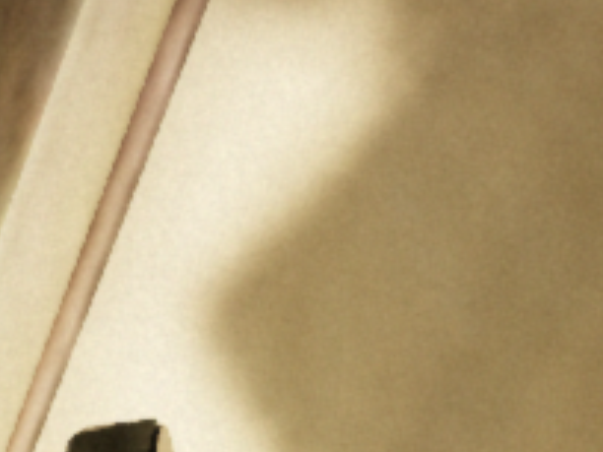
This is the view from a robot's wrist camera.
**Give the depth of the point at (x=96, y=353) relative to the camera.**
Approx. 0.372 m

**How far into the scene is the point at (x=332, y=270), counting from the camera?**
Approx. 0.342 m

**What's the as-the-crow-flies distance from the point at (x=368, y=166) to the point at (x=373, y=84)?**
Approx. 0.020 m

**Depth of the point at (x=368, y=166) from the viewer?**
Approx. 0.339 m

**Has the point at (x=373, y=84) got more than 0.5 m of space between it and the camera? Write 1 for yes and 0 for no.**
0

